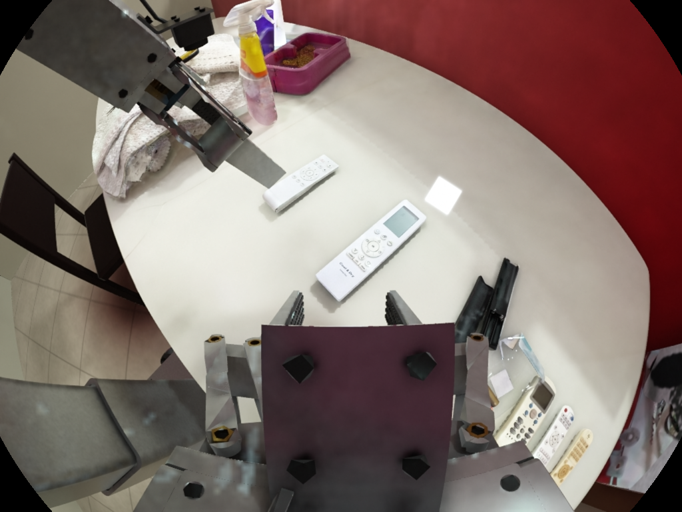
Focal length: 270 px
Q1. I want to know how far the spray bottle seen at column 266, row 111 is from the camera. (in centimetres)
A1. Approximately 46.2 cm.

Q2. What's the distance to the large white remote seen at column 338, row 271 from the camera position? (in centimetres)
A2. Approximately 36.4 cm.

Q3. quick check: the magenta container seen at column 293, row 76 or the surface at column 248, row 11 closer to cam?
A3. The surface at column 248, row 11.

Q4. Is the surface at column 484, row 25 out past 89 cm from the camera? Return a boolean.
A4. False

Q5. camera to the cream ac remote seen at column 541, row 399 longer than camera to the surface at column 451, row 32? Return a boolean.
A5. False

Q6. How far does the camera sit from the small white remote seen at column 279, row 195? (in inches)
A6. Approximately 16.2 in.

